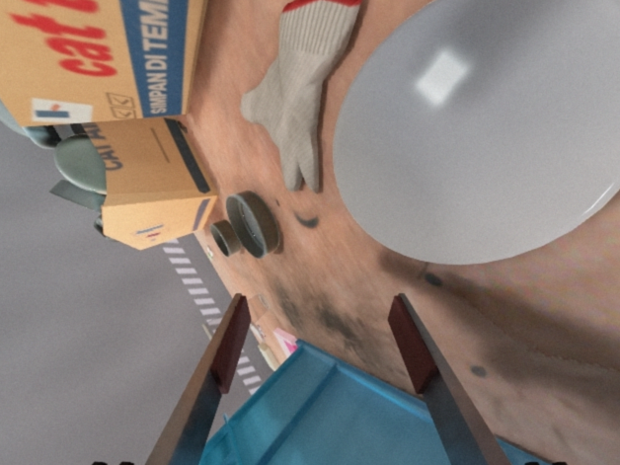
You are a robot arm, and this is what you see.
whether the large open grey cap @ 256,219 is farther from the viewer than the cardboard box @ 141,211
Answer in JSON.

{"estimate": false}

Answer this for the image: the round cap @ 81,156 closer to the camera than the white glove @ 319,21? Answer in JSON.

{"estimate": false}

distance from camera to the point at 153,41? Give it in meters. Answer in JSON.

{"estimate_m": 0.214}

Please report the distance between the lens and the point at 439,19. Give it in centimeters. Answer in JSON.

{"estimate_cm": 6.8}

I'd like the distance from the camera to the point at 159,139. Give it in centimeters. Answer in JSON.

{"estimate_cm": 38.3}

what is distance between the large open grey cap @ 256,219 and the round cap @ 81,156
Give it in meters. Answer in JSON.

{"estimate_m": 0.309}

